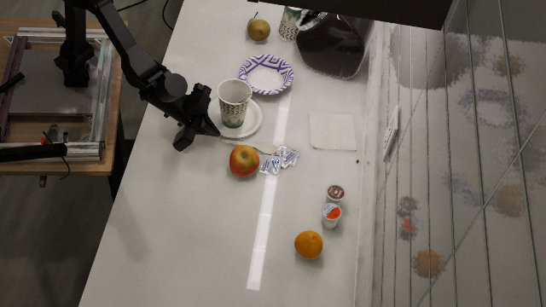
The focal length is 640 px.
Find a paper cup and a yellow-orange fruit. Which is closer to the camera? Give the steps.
Paper cup: pixel (235, 86), depth ≈ 164.3 cm
Yellow-orange fruit: pixel (304, 245), depth ≈ 142.3 cm
Depths: 142.3 < 164.3
Answer: yellow-orange fruit
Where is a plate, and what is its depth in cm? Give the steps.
Position in the image: (270, 74)
Opposite edges: (238, 74), (294, 74)
Apparent size = 294 − 238 = 56 px
Real size ≈ 15.4 cm
Distance = focal length × real size / apparent size = 640 × 15.4 / 56 = 176.0 cm
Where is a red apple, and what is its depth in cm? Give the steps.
Position in the image: (247, 162)
Opposite edges: (244, 144), (244, 176)
Apparent size = 176 − 144 = 32 px
Real size ≈ 7.7 cm
Distance = focal length × real size / apparent size = 640 × 7.7 / 32 = 154.0 cm
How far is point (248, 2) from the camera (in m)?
1.992
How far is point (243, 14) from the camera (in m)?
1.955
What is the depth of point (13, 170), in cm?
164.8
